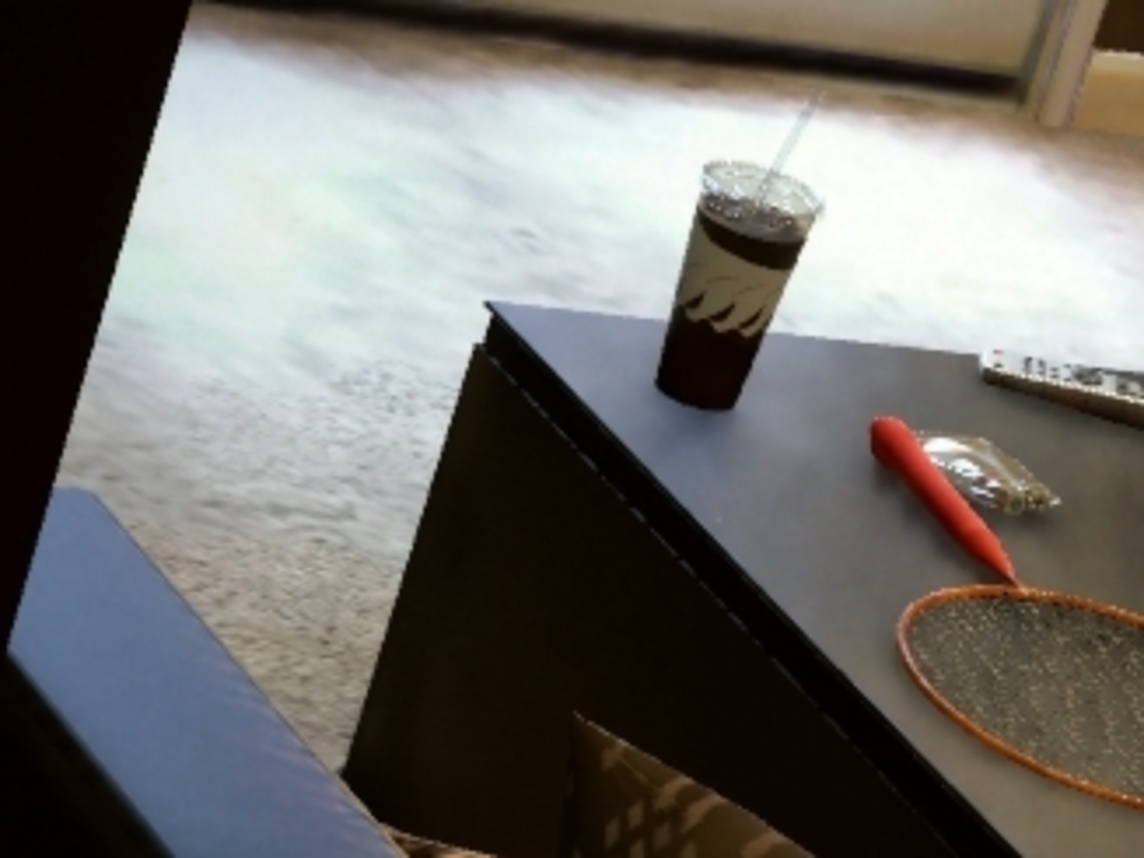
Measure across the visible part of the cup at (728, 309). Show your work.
Real span ~ 6.8 cm
Edges: (675, 291), (769, 324)
Span in pixels = sqrt((769 - 675)**2 + (324 - 291)**2) = 100 px
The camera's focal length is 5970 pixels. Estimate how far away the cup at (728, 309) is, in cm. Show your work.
Distance from the camera = focal length * real span / span in pixels = 5970 * 6.8 / 100 = 406.0 cm
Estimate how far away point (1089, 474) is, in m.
4.240
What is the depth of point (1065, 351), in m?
5.746
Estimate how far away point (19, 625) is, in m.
2.521
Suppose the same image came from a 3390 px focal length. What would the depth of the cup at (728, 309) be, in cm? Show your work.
Distance from the camera = focal length * real span / span in pixels = 3390 * 6.8 / 100 = 230.5 cm
